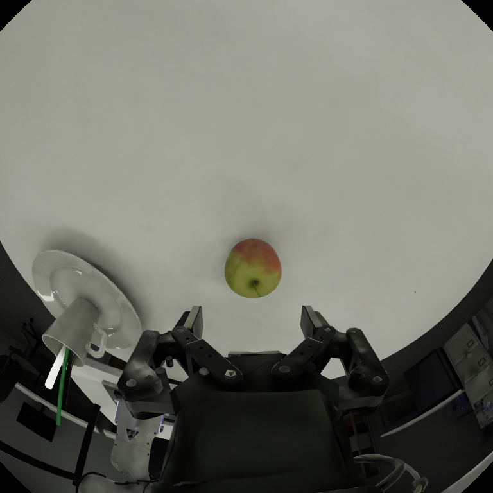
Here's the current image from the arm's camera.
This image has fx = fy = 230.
Are my fingertips within 0.5 meters of the white plate located at (122, 327)? Yes or no?

yes

Please report the left/right offset of the green straw from the gripper. [metres]

left 0.328 meters

State the gripper-frame displacement from the fingertips to the white cup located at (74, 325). [metres]

left 0.288 meters, down 0.088 meters, forward 0.065 meters

From the wrist cam's point of view, where is the surface at (95, 194) relative to the gripper's aim, horizontally and vertically (metres)?

left 0.210 meters, up 0.114 meters

Would you say the surface at (29, 167) is less than 0.9 meters from the gripper's fingertips? Yes or no?

yes

Sideways move to line up with the surface at (390, 196), please. [metres]

right 0.188 meters

In the wrist cam, what up/down offset separates the end effector's pointing axis from the green straw (metres)?

down 0.174 meters

